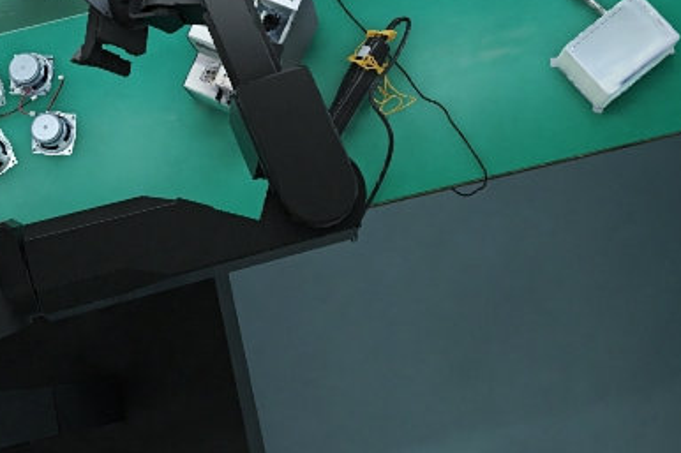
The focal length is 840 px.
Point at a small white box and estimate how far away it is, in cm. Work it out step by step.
Location: (590, 66)
Edges: (592, 23), (638, 79)
Size in the image = sqrt((638 - 592)**2 + (79 - 23)**2) = 72 px
Physical size ~ 10.1 cm
Distance from the camera = focal length * physical size / size in the image = 840 * 10.1 / 72 = 117.8 cm
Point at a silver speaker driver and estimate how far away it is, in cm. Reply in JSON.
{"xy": [53, 127], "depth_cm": 121.2}
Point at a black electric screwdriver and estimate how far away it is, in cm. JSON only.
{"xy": [351, 101], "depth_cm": 118.6}
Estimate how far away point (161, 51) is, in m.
1.261
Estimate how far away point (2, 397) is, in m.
1.152
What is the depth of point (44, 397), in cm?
129.8
